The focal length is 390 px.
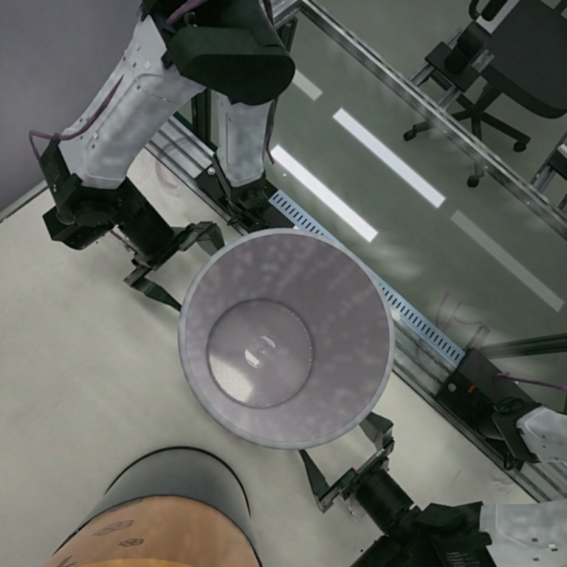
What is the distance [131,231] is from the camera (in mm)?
529

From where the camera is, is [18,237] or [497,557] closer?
[497,557]

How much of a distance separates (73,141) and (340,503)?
661 mm

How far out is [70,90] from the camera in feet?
2.119

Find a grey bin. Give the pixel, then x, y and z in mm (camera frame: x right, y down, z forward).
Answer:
[306, 382], at (40, 176, 691)

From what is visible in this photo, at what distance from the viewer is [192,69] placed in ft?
1.059

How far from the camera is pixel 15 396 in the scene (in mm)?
611

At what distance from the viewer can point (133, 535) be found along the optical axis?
26.5 centimetres

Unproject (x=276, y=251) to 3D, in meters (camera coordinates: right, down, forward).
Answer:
(-0.009, -0.043, 0.516)

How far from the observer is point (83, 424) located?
0.619 meters

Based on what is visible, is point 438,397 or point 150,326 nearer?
point 150,326

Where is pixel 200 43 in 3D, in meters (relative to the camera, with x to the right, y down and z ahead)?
(-0.067, -0.195, 0.316)

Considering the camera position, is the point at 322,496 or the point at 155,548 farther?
the point at 322,496

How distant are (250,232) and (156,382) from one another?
1.040 ft

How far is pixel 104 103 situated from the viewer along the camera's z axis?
0.373 m

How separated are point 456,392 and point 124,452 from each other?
59.1 cm

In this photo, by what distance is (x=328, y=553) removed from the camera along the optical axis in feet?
2.090

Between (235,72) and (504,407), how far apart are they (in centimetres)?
63.0
